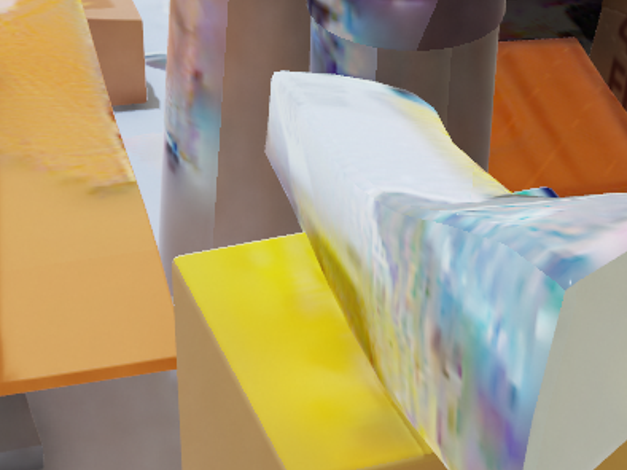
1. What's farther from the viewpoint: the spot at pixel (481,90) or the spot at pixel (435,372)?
The spot at pixel (481,90)
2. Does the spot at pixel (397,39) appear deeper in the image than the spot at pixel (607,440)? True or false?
True
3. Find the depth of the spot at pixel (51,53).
66.7 centimeters
